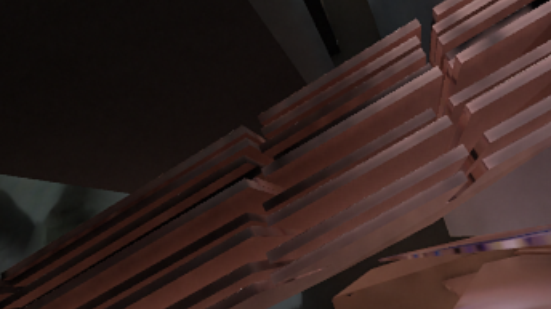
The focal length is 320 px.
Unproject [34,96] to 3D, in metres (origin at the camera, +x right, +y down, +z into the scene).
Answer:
(-0.075, -0.018, 0.127)

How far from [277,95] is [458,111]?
8.9 cm

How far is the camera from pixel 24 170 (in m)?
0.174

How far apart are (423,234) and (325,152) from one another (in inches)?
26.77

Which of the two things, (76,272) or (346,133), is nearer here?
(346,133)

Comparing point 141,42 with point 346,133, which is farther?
point 141,42

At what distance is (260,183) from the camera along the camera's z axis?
9.5cm

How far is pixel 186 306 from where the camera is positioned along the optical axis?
81 millimetres

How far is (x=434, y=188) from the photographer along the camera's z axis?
0.065m

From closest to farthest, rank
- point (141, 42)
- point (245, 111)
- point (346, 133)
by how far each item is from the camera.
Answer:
1. point (346, 133)
2. point (141, 42)
3. point (245, 111)

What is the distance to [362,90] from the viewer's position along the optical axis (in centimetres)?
8.5

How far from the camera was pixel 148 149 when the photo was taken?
178 mm

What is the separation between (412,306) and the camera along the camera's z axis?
335mm

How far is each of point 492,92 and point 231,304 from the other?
3.20 inches

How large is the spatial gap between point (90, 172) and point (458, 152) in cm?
18.2

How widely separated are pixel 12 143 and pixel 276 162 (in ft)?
0.390

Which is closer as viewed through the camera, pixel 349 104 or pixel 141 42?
pixel 349 104

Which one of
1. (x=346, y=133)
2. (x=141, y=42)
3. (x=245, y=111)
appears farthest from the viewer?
(x=245, y=111)

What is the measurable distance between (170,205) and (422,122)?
0.076 meters

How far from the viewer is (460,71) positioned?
0.074 m

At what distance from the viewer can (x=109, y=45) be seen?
0.364 feet

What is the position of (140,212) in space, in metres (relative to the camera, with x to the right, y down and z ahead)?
(-0.040, 0.019, 0.111)

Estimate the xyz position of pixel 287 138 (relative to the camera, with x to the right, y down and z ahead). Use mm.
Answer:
(5, -4, 91)
